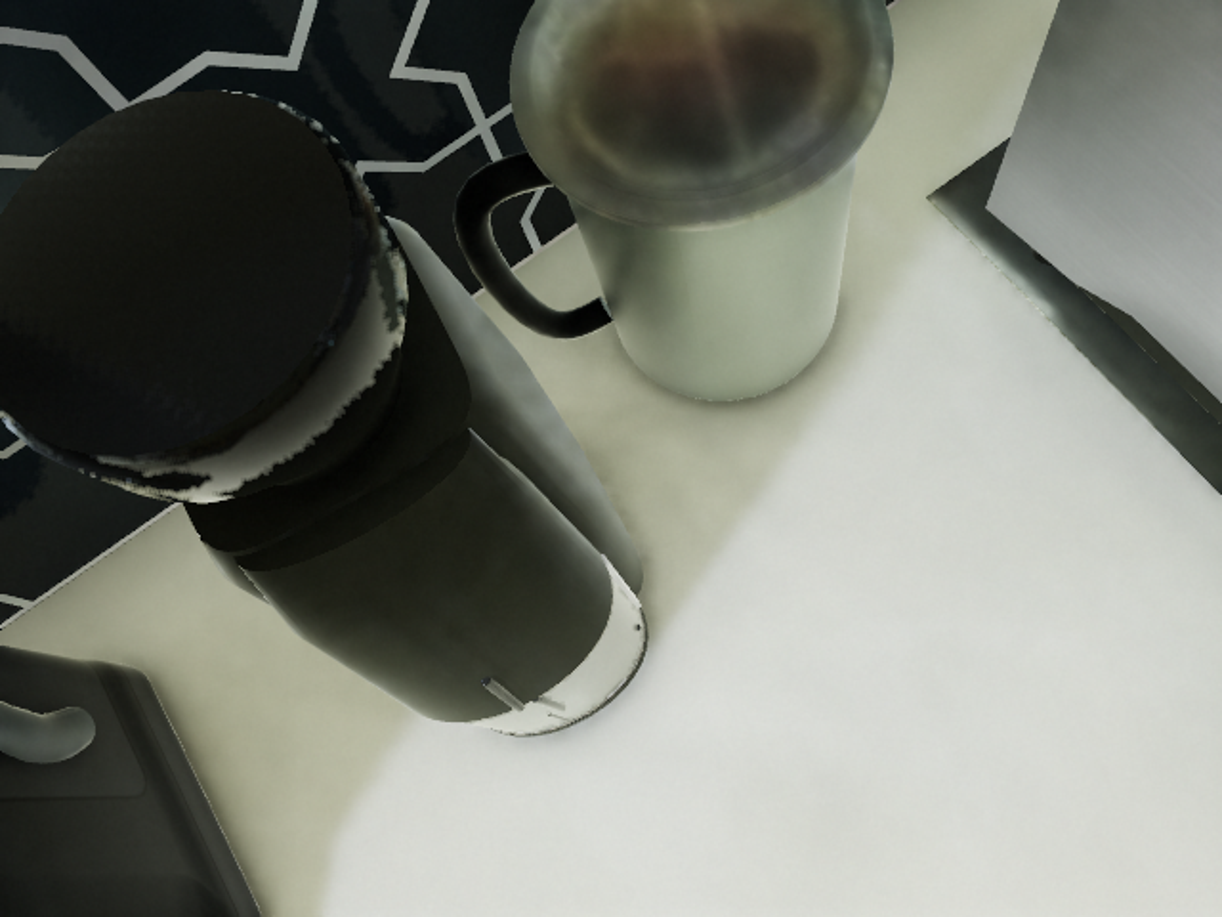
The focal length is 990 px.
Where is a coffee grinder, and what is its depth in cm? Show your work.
Location: (407, 442)
Edges: (225, 576), (444, 263)
Span in pixels = √((444 − 225)² + (576 − 263)²) = 382 px
Actual span ≈ 10.9 cm
Depth = focal length × actual span ÷ span in pixels = 990 × 10.9 ÷ 382 = 28.2 cm
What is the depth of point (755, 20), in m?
0.343
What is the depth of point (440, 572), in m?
0.277
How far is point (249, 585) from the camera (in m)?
0.277
